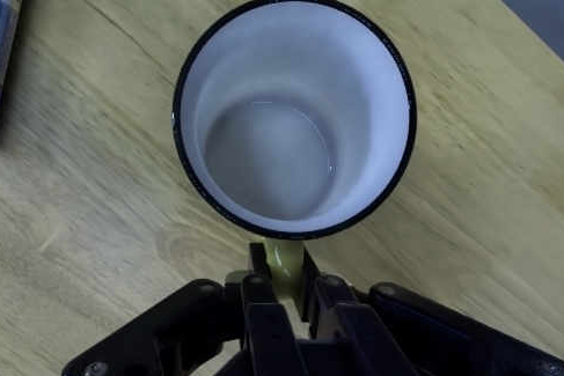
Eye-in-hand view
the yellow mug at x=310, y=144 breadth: 4 inches
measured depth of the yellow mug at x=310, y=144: 8 inches
